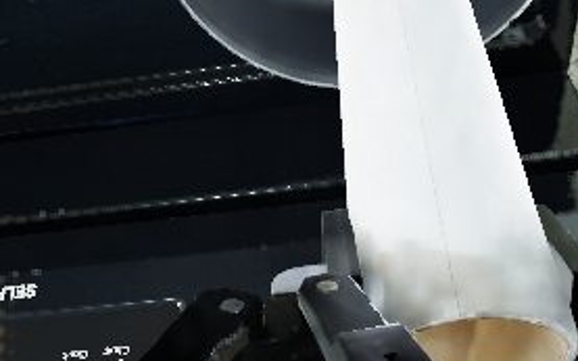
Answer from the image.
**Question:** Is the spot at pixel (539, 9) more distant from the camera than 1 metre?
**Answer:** No.

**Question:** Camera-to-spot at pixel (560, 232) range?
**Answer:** ~0.147 metres.

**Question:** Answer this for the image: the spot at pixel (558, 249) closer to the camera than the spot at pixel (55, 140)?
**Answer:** Yes.

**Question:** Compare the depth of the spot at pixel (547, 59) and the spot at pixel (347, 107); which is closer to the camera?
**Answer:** The spot at pixel (347, 107).

